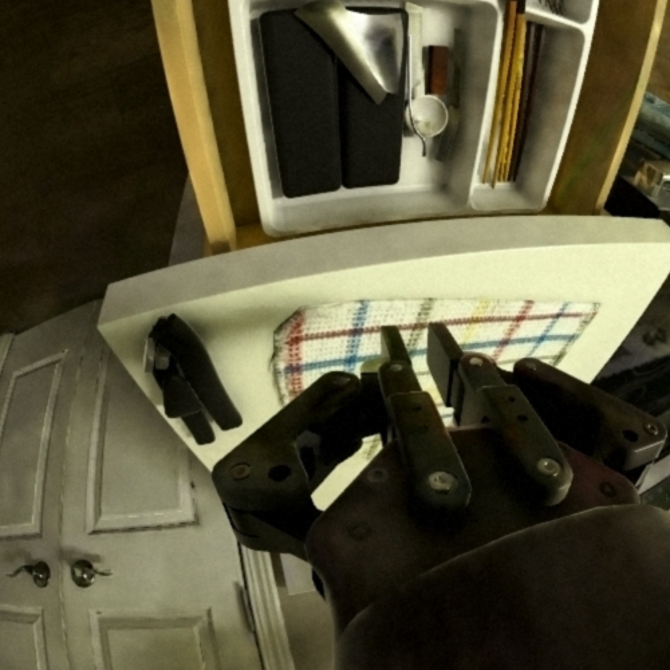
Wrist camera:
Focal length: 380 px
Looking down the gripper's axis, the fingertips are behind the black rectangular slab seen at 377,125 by 168 millimetres.
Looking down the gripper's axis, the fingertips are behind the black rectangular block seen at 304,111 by 148 millimetres.
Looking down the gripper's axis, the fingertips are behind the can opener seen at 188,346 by 29 millimetres.
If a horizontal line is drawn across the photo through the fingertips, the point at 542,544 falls below it.
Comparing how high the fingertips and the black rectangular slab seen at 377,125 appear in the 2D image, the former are lower.
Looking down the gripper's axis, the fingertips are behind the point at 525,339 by 116 millimetres.
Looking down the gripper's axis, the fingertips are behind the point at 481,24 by 142 millimetres.
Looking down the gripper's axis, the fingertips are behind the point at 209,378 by 44 millimetres.
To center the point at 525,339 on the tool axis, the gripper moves 129 millimetres to the right and 52 millimetres down.
